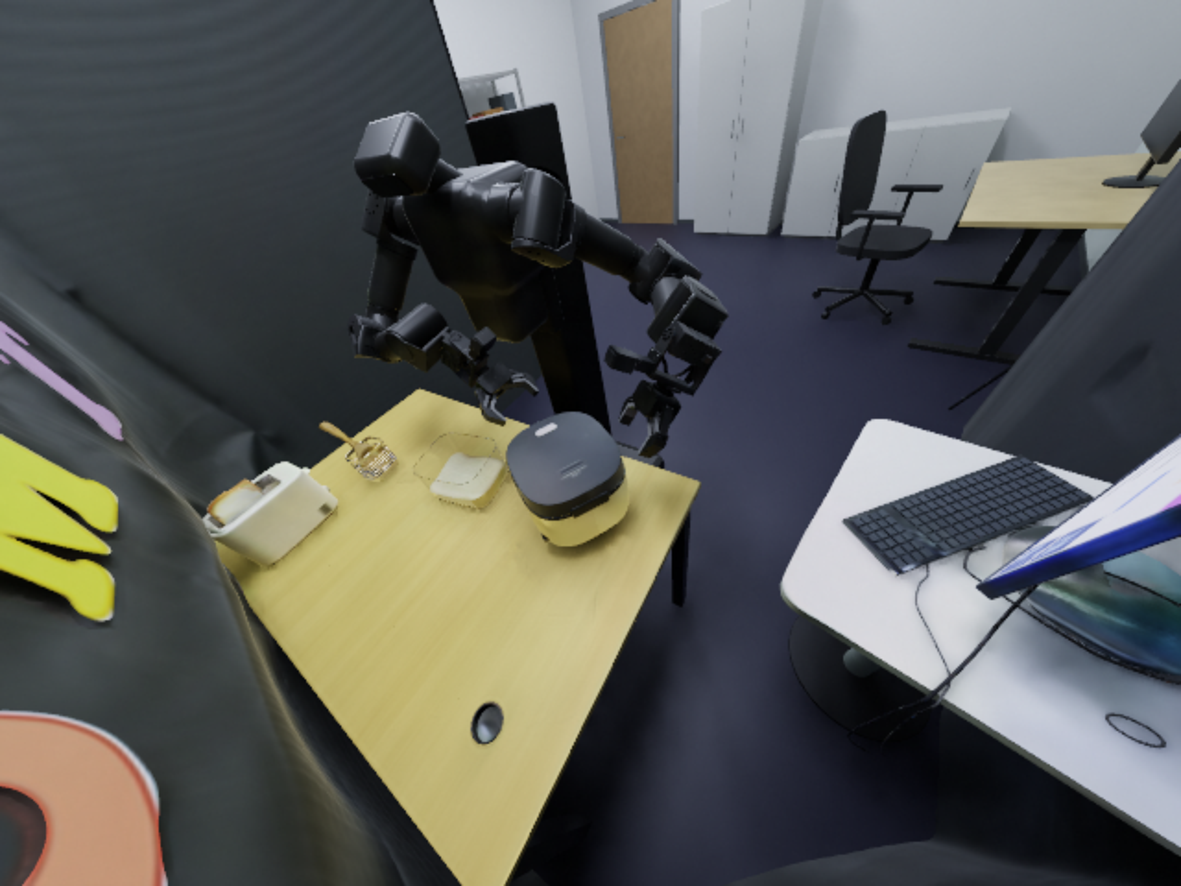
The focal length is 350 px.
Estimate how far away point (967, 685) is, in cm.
52.1
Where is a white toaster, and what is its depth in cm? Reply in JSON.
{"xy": [298, 502], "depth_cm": 92.5}
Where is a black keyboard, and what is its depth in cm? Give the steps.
Location: (905, 539)
Edges: (956, 478), (980, 544)
Span in pixels = sqrt((980 - 956)**2 + (544 - 478)**2) = 70 px
Real span ~ 14.7 cm
Depth = focal length * real span / span in pixels = 350 * 14.7 / 70 = 73.5 cm
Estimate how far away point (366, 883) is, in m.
0.449
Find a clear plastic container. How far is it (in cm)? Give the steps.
Location: (478, 484)
Edges: (419, 457), (505, 479)
Span in pixels = sqrt((505 - 419)**2 + (479 - 457)**2) = 89 px
Real span ~ 24.3 cm
Depth = focal length * real span / span in pixels = 350 * 24.3 / 89 = 95.6 cm
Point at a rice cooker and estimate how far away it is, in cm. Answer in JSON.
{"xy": [569, 475], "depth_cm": 70.4}
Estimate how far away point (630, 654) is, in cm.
128.3
